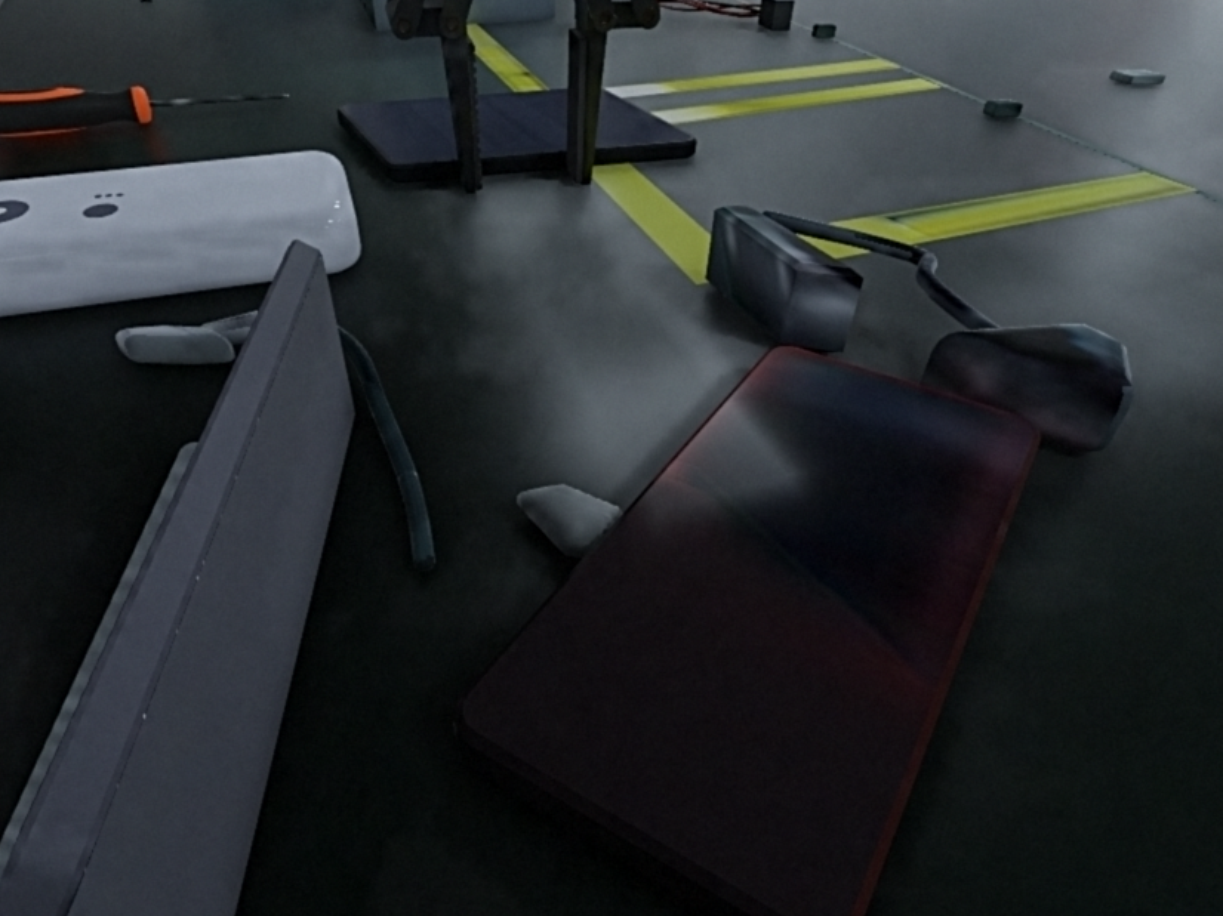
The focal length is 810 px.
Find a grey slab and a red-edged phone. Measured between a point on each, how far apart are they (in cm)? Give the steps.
Grey slab: at (110, 736), depth ≈ 10.4 cm
Red-edged phone: at (692, 660), depth ≈ 16.8 cm
Offset in the image plane ≈ 8.6 cm
Depth offset = 16.8 − 10.4 = 6.4 cm
Straight-line distance = √(offset in the image plane² + depth offset²) = √(8.6² + 6.4²) = 10.7 cm
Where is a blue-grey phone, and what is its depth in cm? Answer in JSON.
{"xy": [419, 144], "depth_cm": 40.3}
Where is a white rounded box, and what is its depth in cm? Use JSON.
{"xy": [184, 240], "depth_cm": 29.4}
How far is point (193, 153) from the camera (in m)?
0.42
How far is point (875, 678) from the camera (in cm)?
16.5
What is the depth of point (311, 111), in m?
0.47
